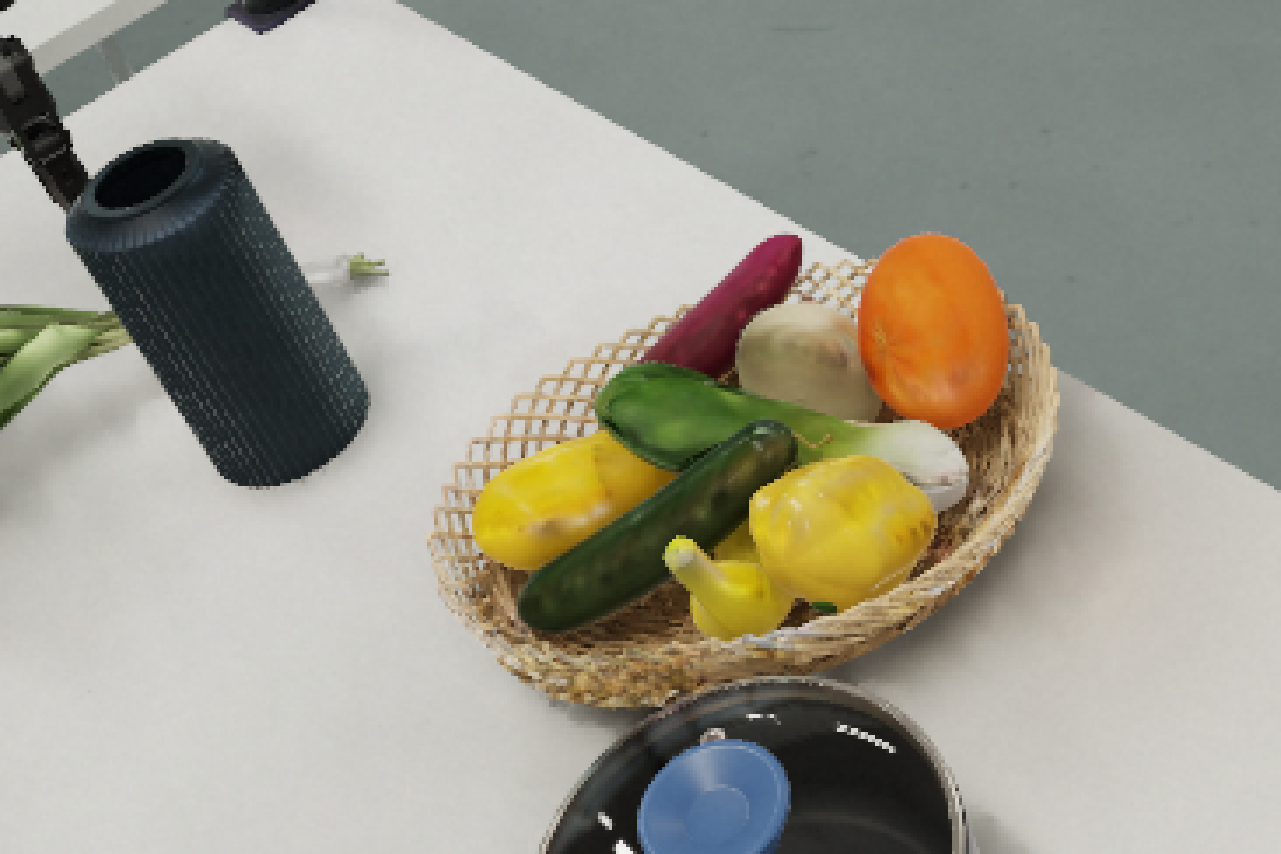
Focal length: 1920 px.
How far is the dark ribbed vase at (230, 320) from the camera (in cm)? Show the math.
True size ~ 20.6 cm
Opposite edges: (122, 154), (325, 465)
Size in pixels = sqrt((325 - 122)**2 + (465 - 154)**2) = 371 px
Depth = focal length * true size / size in pixels = 1920 * 20.6 / 371 = 106.6 cm
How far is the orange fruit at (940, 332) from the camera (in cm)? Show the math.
True size ~ 7.4 cm
Opposite edges: (858, 332), (1007, 332)
Size in pixels = 1007 - 858 = 149 px
Depth = focal length * true size / size in pixels = 1920 * 7.4 / 149 = 95.4 cm
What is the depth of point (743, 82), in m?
2.68
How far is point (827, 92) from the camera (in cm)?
260.6
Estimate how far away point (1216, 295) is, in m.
2.11
